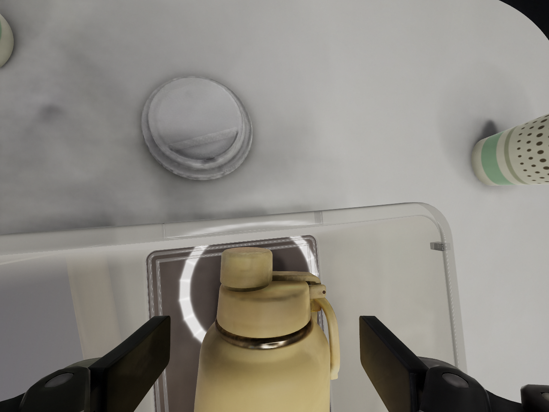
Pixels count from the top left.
The span of the white cup lid at (199, 131) from edge to edge is 9 cm.
The scene depth at the white cup lid at (199, 131) is 17 cm.
